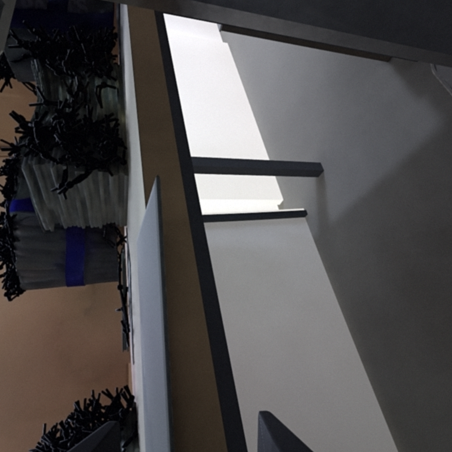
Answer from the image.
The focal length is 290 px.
Q: Along the direction of approach, how far does the single flat bag at (151, 252) lie ahead of the tips?
A: about 5.4 centimetres
Q: What's the left/right, up/down, in/out move that gets the jaws onto point (91, 175)?
A: left 13.7 centimetres / up 9.2 centimetres / forward 28.9 centimetres
Q: The gripper needs to line up with the single flat bag at (151, 252); what side-to-side move does that take?
A: left 2.0 centimetres
Q: How much should the hand move up or down, in its own frame, to line up with the single flat bag at (151, 252)?
A: up 4.1 centimetres
